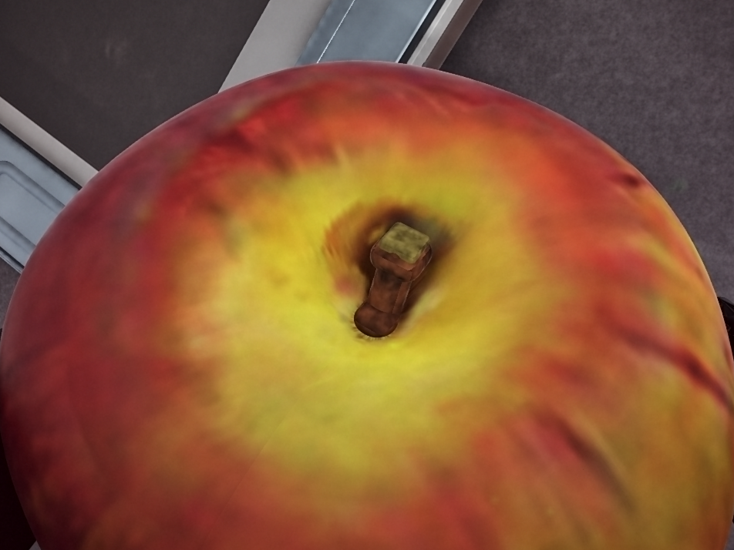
Can you tell if the surface at 410,9 is closer to the camera than the surface at 446,524?
No.

Tell me which of the surface at 251,68 and the surface at 6,543 is more distant from the lens. Tell me briefly.
The surface at 251,68, I'd say.

the depth at the surface at 267,347? Tell me briefly.
5.5 cm, roughly.

How much larger is the depth of the surface at 638,139 than that of the surface at 437,289? Tell me briefly.
11.5 cm farther.

Tell me how far it is between the surface at 6,543 and the surface at 267,347. Tell me briefly.
About 3.7 cm, straight-line.

how far away is the surface at 251,68 from the surface at 446,524
Answer in a sentence.
They're about 13.6 cm apart.

Straight-line distance, the surface at 638,139 to the surface at 410,9? Tell me briefly.
About 7.0 cm, straight-line.

